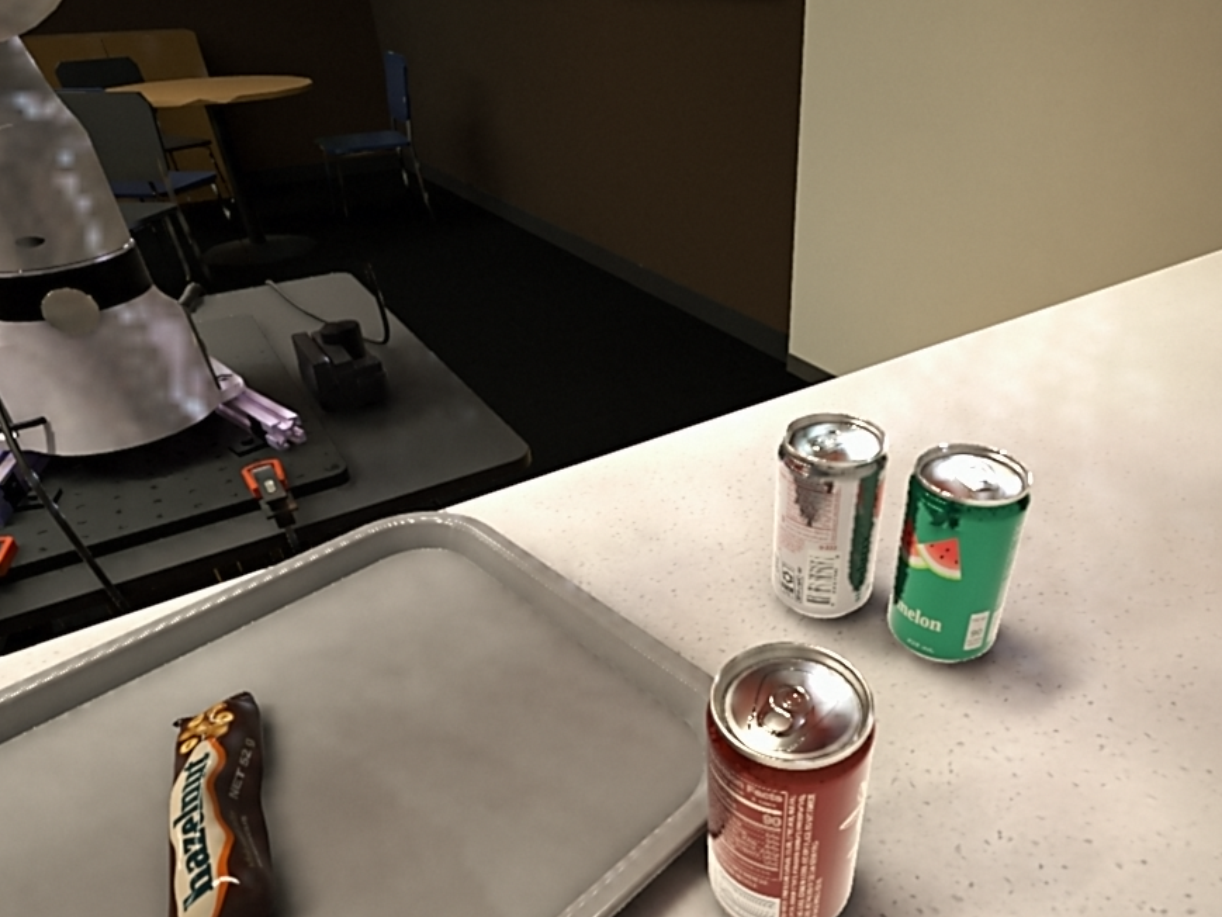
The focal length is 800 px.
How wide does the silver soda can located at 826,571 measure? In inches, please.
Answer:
That'd be about 2.2 inches.
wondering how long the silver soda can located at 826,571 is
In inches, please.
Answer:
Somewhere around 4.4 inches.
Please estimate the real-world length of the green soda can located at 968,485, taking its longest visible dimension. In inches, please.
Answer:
Roughly 4.4 inches at its longest.
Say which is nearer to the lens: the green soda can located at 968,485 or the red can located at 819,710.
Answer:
The red can is closer.
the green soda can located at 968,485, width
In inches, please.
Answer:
Close to 2.2 inches.
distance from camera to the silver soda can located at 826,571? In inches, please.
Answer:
Approximately 16.9 inches.
